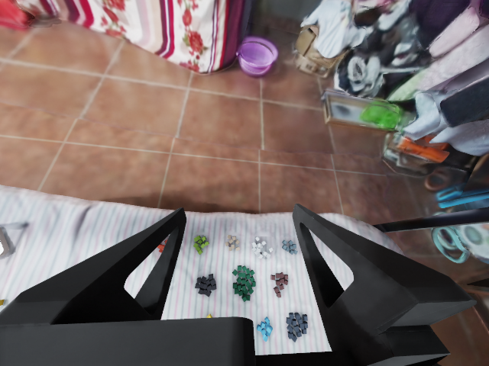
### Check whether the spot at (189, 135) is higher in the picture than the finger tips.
Yes.

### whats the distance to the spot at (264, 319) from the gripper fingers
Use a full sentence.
Distance from the claw tips to the spot at (264, 319) is estimated at 392 millimetres.

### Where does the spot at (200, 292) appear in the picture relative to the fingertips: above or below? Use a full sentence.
In the picture, the spot at (200, 292) is below the fingertips.

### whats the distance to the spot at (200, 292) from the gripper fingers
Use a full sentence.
Distance from the claw tips to the spot at (200, 292) is estimated at 343 millimetres.

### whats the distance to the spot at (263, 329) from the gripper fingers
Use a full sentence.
Distance from the claw tips to the spot at (263, 329) is estimated at 398 millimetres.

